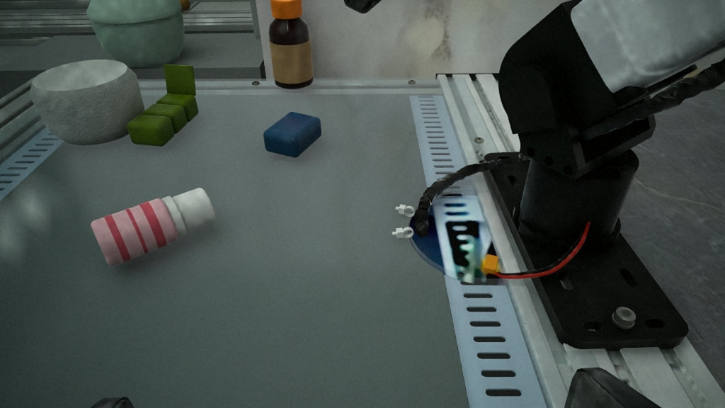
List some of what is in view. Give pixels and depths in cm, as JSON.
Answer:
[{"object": "syrup bottle", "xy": [299, 61], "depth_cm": 52.1}, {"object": "white container", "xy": [71, 89], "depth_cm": 40.1}, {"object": "striped bottle", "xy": [153, 218], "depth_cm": 29.9}]

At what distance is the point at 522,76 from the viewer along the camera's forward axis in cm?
25.6

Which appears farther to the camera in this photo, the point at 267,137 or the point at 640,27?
the point at 267,137

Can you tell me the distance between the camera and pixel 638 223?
1.148 feet

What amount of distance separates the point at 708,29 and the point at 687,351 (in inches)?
6.62

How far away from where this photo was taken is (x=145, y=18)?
1.839 ft

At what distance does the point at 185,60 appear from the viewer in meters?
0.627

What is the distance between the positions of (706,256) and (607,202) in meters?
0.106

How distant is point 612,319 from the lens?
0.851ft

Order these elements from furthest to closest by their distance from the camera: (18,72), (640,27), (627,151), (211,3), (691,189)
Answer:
1. (211,3)
2. (18,72)
3. (691,189)
4. (627,151)
5. (640,27)

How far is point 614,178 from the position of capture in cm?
27.2

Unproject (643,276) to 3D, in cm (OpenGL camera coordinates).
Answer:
(17.5, -4.5, -28.7)

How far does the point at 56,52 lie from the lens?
66.1 centimetres

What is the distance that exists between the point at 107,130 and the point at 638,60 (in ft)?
1.390

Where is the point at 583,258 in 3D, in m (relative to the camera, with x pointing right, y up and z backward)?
(0.145, -0.036, -0.300)

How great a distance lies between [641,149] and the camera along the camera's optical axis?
1.446ft

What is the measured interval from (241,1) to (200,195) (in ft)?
2.485

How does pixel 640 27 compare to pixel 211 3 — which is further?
pixel 211 3
